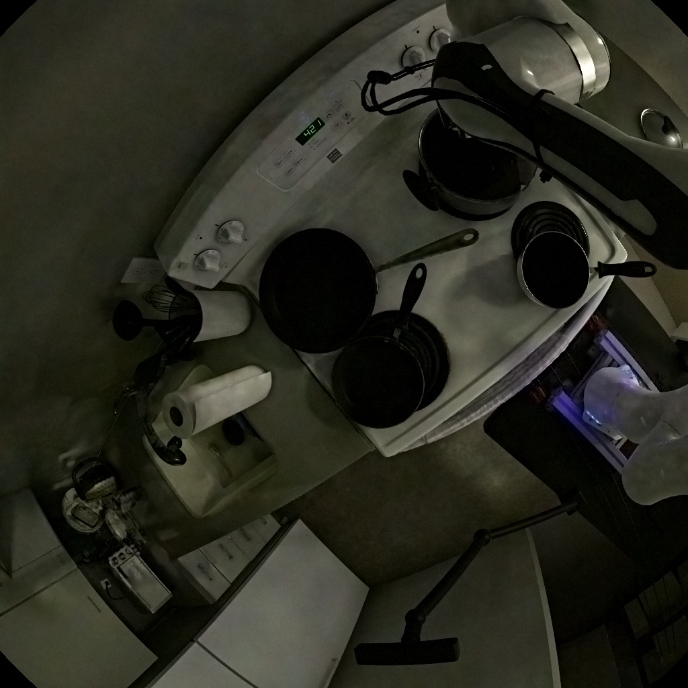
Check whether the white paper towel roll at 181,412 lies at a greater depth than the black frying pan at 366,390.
no
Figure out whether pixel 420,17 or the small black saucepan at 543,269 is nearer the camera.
pixel 420,17
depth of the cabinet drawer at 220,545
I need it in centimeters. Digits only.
141.9
